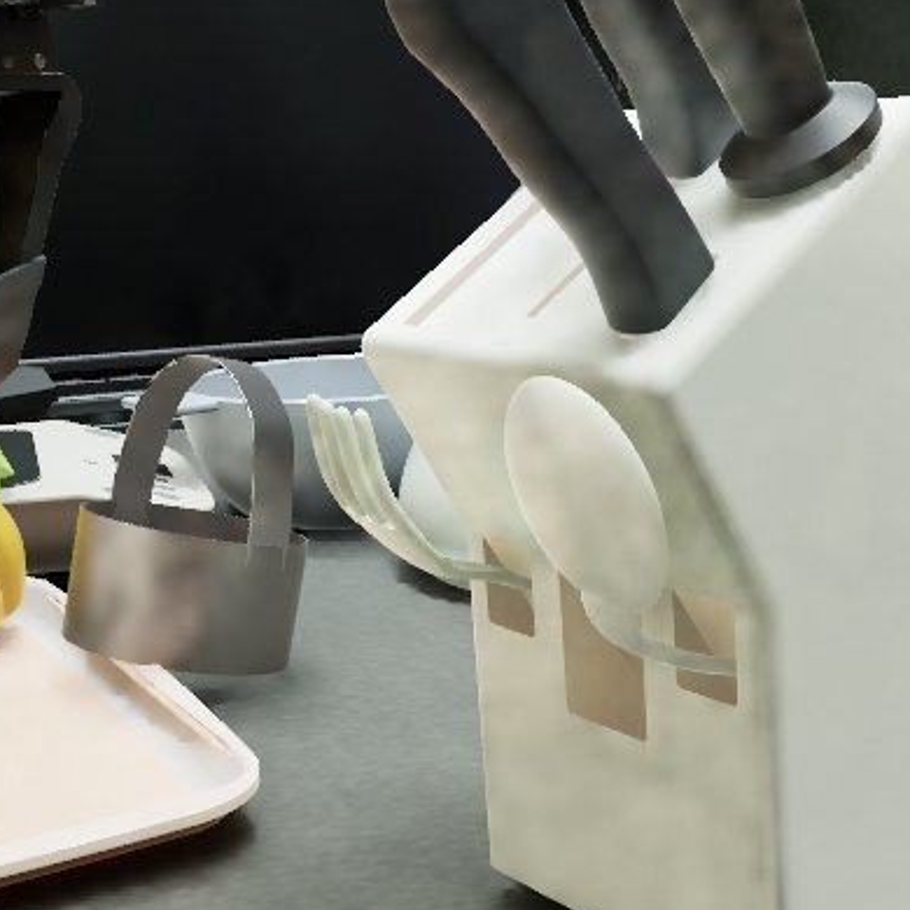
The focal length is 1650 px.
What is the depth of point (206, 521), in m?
0.453
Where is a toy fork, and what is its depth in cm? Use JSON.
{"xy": [381, 516], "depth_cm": 25.1}
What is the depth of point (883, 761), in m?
0.251
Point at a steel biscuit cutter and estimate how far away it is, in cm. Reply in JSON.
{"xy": [152, 586], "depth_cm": 39.9}
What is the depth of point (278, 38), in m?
0.955
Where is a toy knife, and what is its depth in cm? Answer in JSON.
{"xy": [579, 150], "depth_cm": 20.0}
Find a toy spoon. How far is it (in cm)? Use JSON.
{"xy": [572, 444], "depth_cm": 20.9}
